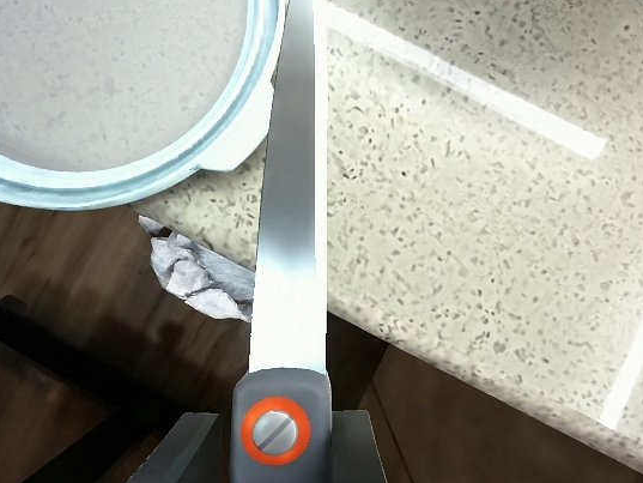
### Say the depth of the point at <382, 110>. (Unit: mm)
178 millimeters

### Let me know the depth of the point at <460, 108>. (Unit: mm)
178 millimeters

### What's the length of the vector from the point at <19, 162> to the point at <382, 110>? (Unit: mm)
167 millimeters

